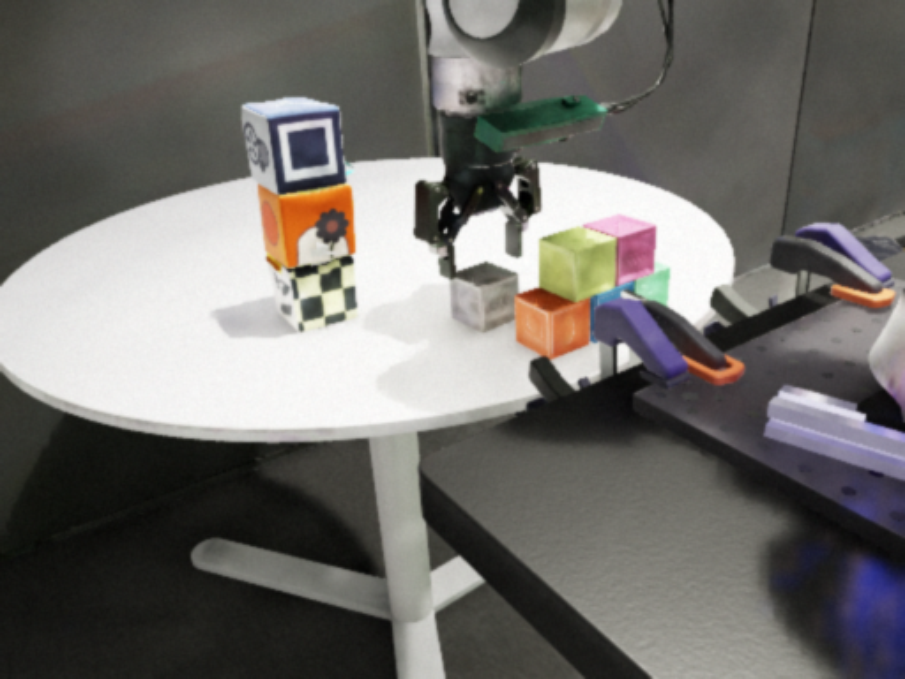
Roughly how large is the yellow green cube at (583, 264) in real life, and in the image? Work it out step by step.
Physical span ≈ 7.3 cm
Opposite edges: (539, 264), (614, 264)
Span in the image = 614 - 539 = 75 px
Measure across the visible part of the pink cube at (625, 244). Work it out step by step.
Physical span ≈ 7.5 cm
Opposite edges: (615, 214), (638, 279)
Span in the image = sqrt((638 - 615)^2 + (279 - 214)^2) = 69 px
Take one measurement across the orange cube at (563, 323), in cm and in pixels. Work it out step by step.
Physical span ≈ 7.4 cm
Opposite edges: (516, 323), (589, 323)
Span in the image = 589 - 516 = 73 px
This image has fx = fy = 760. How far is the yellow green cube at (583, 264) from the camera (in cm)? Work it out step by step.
Distance = focal length * physical span / span in the image = 760 * 7.3 / 75 = 74.0 cm
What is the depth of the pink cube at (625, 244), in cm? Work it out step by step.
Distance = focal length * physical span / span in the image = 760 * 7.5 / 69 = 82.6 cm
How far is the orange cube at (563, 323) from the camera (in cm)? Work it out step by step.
Distance = focal length * physical span / span in the image = 760 * 7.4 / 73 = 77.0 cm
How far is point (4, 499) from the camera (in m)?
1.56
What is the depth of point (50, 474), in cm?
159.1
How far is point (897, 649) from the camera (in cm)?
31.9
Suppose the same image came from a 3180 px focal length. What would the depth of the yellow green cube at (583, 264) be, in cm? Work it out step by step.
Distance = focal length * physical span / span in the image = 3180 * 7.3 / 75 = 309.5 cm
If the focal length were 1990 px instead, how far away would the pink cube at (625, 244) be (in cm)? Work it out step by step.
Distance = focal length * physical span / span in the image = 1990 * 7.5 / 69 = 216.3 cm
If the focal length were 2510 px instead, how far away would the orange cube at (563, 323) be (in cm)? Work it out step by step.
Distance = focal length * physical span / span in the image = 2510 * 7.4 / 73 = 254.4 cm
